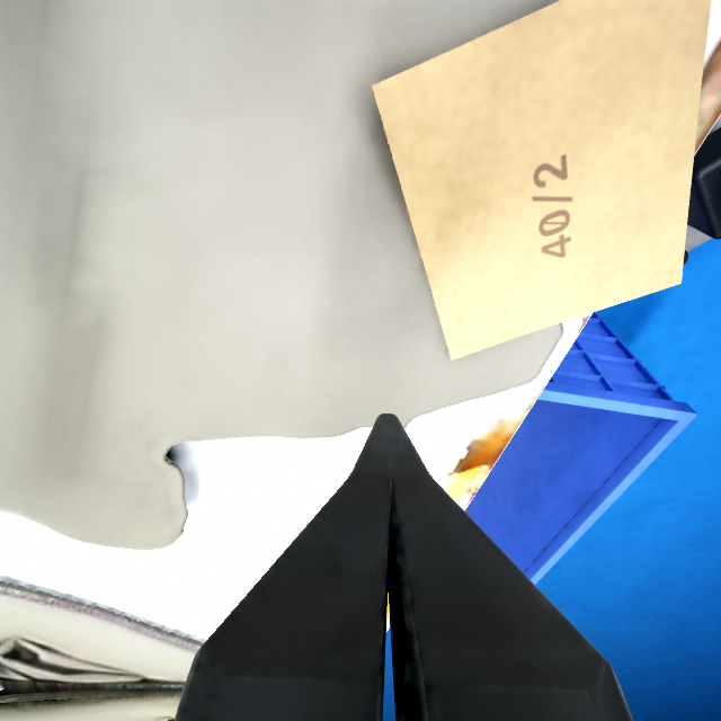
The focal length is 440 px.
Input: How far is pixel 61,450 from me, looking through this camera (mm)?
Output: approximately 178 millimetres
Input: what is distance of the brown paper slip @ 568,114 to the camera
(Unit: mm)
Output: approximately 133 millimetres
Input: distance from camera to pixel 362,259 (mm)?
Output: approximately 158 millimetres
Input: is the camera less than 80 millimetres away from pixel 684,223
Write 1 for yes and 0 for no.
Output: 0
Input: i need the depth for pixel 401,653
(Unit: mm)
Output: approximately 87 millimetres
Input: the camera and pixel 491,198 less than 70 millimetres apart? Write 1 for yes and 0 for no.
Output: 0
